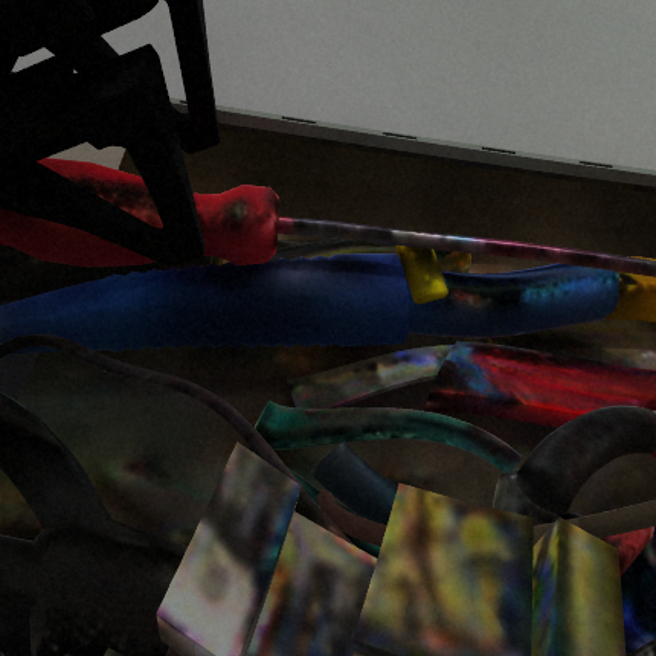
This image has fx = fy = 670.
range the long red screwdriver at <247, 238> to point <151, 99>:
89 mm
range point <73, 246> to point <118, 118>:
89 mm
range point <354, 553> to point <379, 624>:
36 mm
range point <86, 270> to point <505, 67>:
246 mm
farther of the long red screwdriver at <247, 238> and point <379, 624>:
The long red screwdriver at <247, 238>
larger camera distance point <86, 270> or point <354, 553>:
Point <86, 270>
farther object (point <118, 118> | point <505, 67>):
Point <505, 67>
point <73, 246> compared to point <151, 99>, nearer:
Point <151, 99>
